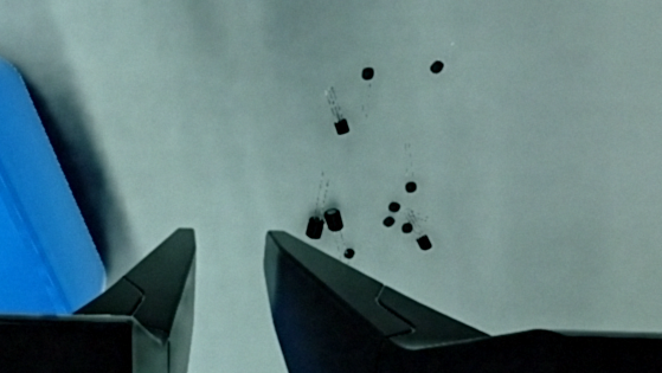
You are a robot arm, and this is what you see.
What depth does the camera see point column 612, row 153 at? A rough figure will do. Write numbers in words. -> Twenty-three centimetres
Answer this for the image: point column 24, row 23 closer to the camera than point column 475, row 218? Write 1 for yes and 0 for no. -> 1
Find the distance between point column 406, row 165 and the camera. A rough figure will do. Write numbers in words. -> Twenty centimetres
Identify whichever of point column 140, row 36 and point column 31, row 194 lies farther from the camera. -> Point column 140, row 36
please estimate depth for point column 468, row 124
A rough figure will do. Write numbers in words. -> Twenty-one centimetres
